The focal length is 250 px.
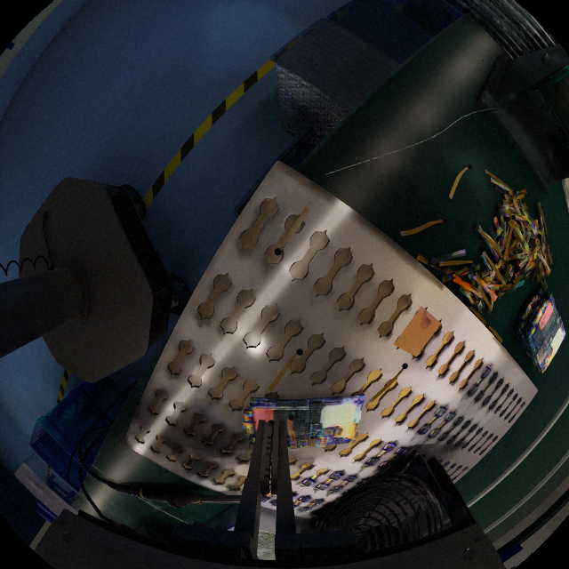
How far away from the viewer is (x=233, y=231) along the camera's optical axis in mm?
124

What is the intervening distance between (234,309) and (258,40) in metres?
1.229

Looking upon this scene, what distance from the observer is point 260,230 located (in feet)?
0.406

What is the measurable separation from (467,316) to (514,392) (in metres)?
0.125

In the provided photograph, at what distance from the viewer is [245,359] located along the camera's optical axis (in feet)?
0.452

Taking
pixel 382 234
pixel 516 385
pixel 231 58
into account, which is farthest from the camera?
pixel 231 58

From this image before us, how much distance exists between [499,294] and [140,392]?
27.2 centimetres

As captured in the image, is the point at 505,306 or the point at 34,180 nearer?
the point at 505,306

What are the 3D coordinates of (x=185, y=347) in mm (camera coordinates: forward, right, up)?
(140, -59, -37)

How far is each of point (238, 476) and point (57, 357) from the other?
2.957 ft

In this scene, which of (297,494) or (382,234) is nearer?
(382,234)

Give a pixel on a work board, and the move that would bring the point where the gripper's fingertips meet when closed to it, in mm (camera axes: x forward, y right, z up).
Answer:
(247, 299), offset (4, -13, 75)

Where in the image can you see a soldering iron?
[175, 494]

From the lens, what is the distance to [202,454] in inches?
6.13

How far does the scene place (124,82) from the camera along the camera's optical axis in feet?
2.449

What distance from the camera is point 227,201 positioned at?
878 mm

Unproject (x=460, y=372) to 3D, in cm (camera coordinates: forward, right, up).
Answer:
(14.2, 12.6, -6.3)

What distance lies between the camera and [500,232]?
126 mm

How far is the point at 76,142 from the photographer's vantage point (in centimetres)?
80.0
